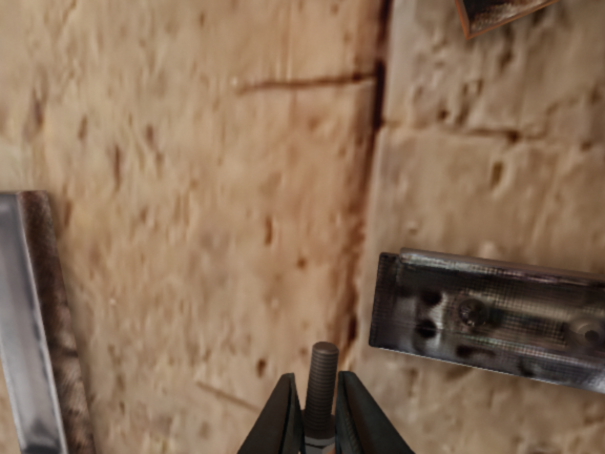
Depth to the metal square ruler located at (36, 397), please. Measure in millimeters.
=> roughly 149 mm
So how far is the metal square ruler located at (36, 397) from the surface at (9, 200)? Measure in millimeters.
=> roughly 81 mm
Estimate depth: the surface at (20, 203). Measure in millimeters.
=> roughly 132 mm
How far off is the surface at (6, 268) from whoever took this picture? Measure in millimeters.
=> roughly 141 mm
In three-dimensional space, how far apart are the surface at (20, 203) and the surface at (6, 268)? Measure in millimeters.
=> roughly 29 mm
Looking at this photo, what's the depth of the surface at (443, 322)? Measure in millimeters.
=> roughly 107 mm
